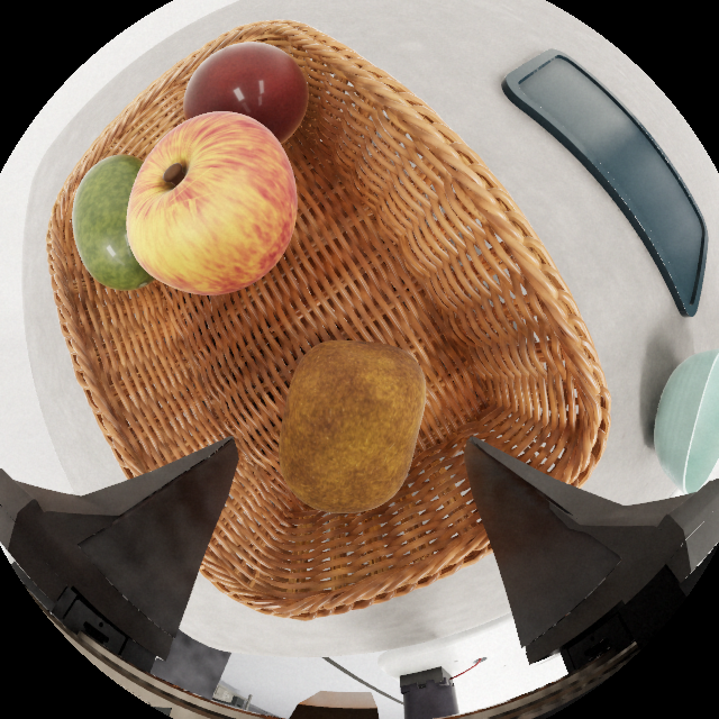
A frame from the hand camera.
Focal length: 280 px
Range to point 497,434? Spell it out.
One hundred eighteen millimetres
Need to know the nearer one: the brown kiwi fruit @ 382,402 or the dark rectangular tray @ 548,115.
The brown kiwi fruit
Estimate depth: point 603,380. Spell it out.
Seventy-six millimetres
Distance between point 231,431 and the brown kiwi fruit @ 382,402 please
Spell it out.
One hundred millimetres
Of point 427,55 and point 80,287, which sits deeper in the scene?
Point 427,55
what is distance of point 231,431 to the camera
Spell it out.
One hundred forty millimetres
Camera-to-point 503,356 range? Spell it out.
One hundred eight millimetres
